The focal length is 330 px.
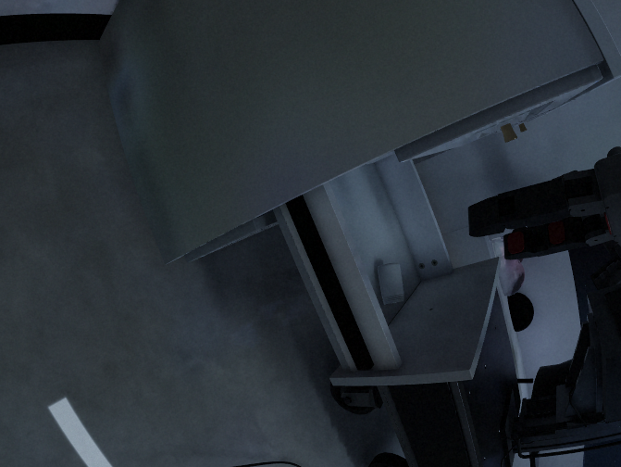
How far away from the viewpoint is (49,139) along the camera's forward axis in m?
0.488

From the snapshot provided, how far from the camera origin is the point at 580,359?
615mm

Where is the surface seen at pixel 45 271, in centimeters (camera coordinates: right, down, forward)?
(-45.3, 6.6, 44.1)

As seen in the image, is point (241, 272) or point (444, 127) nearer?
point (444, 127)

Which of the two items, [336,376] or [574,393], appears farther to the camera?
[574,393]

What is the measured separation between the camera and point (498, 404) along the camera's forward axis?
2.219ft

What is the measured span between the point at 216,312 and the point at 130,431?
0.311 meters

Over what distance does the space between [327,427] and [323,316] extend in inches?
21.56

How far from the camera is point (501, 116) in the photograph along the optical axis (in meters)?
0.241

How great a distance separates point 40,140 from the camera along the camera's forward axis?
0.472 metres

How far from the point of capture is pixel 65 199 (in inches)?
19.57

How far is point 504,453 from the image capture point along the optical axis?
652 mm

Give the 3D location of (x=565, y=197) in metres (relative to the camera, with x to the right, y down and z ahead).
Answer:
(0.287, -0.040, 0.297)

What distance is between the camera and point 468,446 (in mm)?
530

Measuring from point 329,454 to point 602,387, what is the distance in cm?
72.1

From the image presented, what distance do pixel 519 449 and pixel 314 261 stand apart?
0.778 m

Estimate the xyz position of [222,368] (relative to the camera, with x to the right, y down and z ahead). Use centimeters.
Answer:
(-18.8, 28.6, 65.1)

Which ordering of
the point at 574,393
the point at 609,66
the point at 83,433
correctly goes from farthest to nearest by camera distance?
the point at 574,393 → the point at 83,433 → the point at 609,66

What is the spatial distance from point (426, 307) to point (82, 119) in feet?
2.540

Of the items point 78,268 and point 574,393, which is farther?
point 574,393

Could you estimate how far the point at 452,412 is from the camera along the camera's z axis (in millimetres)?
536

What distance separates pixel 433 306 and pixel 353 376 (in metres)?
0.208

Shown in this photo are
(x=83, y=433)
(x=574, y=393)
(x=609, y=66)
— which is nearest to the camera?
(x=609, y=66)
